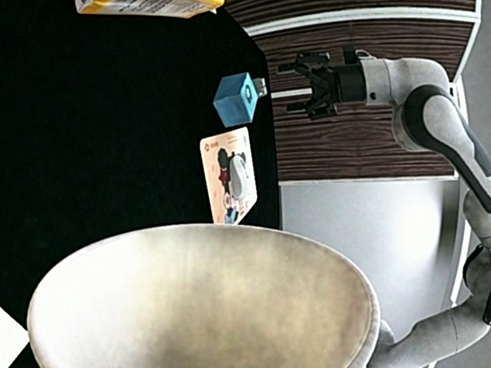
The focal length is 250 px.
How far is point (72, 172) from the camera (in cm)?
22.0
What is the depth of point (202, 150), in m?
0.444
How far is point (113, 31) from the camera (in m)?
0.256
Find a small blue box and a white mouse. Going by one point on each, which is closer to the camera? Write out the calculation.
Small blue box: at (237, 103), depth ≈ 47.5 cm
White mouse: at (239, 184), depth ≈ 54.2 cm
Compare the depths: 47.5 < 54.2
Answer: small blue box
